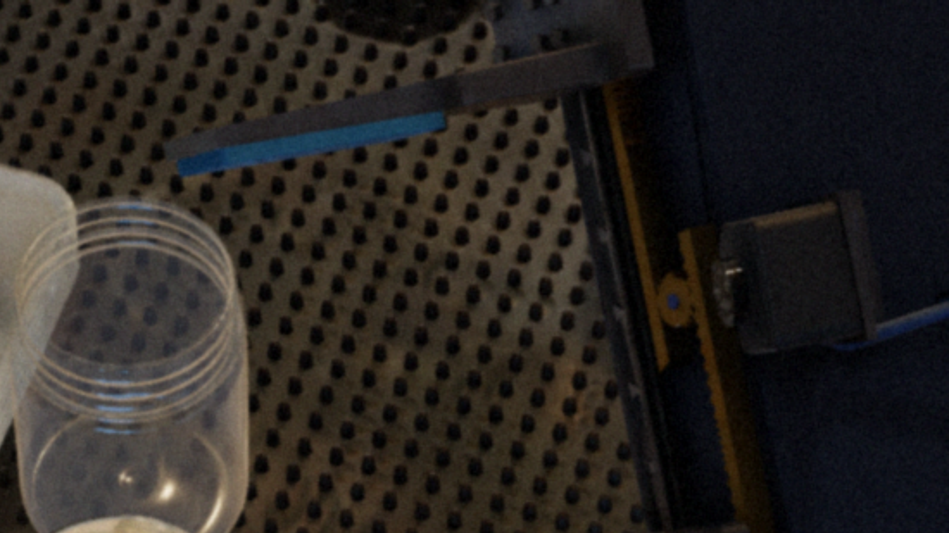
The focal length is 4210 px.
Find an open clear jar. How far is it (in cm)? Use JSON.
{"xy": [175, 395], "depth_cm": 106.5}
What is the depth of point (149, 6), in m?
1.248
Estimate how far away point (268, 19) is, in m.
1.246
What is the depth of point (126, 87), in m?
1.230
